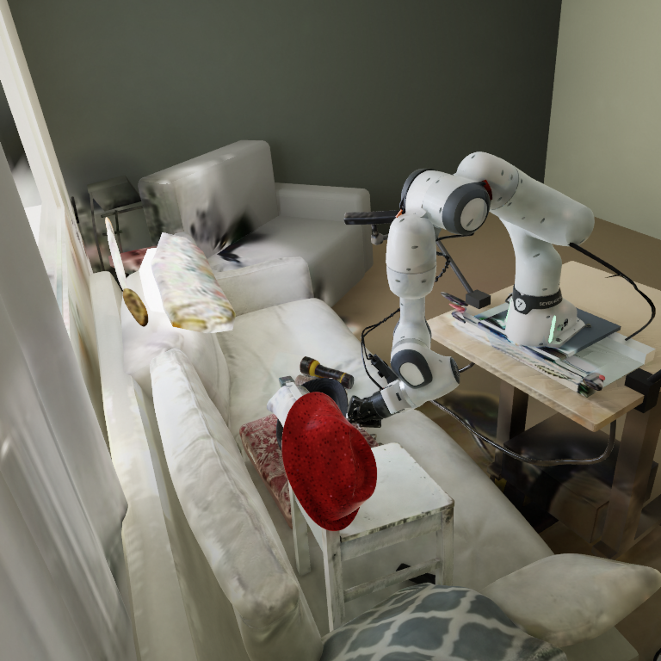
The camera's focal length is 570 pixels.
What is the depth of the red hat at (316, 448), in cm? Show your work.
Actual size ≈ 23.1 cm
Edges: (290, 408), (358, 510)
Size in pixels = √((358 - 290)² + (510 - 408)²) = 123 px
Depth = focal length × actual size / size in pixels = 570 × 23.1 / 123 = 107.0 cm
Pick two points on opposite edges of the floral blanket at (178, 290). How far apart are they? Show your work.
Actual size ≈ 26.0 cm
Edges: (149, 306), (213, 272)
Size in pixels = √((213 - 149)² + (306 - 272)²) = 72 px
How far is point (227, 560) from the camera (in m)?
1.036
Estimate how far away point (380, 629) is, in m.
1.036
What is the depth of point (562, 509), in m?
1.901
